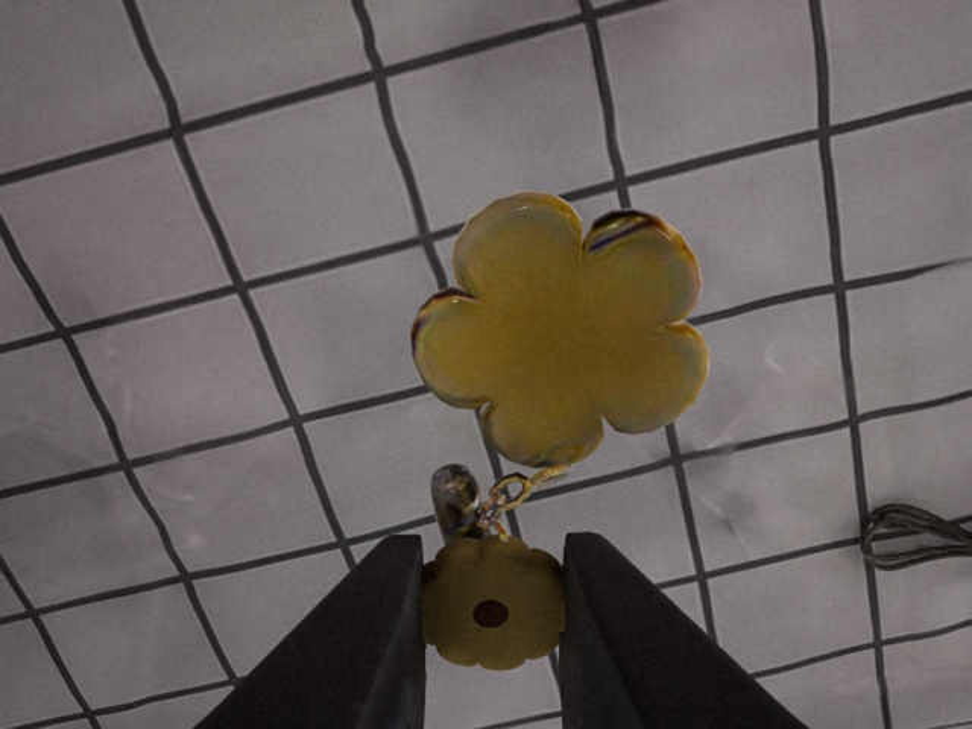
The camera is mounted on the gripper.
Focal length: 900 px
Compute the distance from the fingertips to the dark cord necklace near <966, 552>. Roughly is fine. approximately 0.22 m
